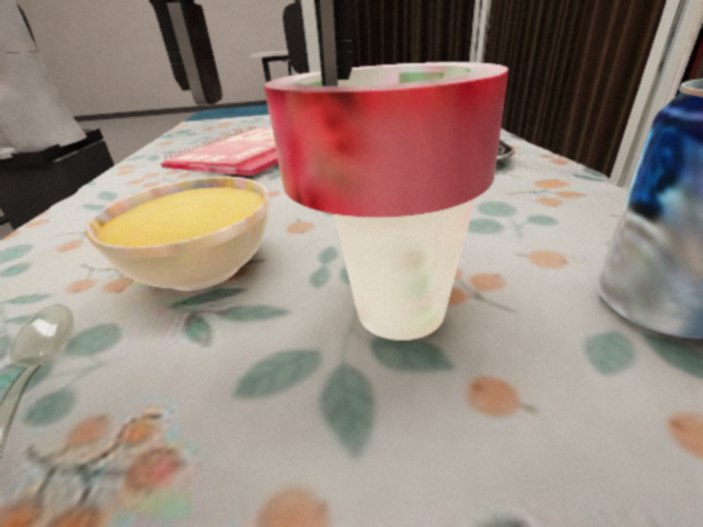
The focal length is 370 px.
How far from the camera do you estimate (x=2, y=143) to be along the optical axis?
593 millimetres

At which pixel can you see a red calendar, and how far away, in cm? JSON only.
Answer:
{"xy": [254, 150], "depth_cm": 51.2}

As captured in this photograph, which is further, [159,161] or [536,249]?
[159,161]

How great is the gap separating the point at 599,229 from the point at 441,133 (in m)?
0.230

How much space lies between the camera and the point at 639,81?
488 mm

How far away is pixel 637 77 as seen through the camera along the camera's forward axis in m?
0.489

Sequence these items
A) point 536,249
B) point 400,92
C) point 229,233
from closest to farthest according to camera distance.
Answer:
point 400,92
point 229,233
point 536,249

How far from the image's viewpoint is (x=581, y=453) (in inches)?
5.64

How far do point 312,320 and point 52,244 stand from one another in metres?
0.277

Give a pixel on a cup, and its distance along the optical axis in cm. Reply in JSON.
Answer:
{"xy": [396, 276], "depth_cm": 17.3}

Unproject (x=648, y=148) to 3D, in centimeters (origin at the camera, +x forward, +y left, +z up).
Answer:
(17.5, -14.2, 5.5)

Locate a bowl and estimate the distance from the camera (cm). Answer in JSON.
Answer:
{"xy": [220, 251], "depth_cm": 22.3}

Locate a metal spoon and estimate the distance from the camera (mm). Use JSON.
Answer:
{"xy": [54, 325], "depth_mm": 227}

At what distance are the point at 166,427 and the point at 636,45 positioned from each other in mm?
665

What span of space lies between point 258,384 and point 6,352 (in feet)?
0.525

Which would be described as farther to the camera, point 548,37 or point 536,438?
point 548,37

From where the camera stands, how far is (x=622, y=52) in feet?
1.655

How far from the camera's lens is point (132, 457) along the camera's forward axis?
15.4 centimetres

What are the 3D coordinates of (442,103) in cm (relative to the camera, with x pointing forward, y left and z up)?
(12.5, -3.1, 5.5)

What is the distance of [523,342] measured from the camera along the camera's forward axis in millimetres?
195

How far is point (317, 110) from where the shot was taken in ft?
0.434

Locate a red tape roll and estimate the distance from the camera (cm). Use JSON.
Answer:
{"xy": [409, 131], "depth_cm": 12.8}
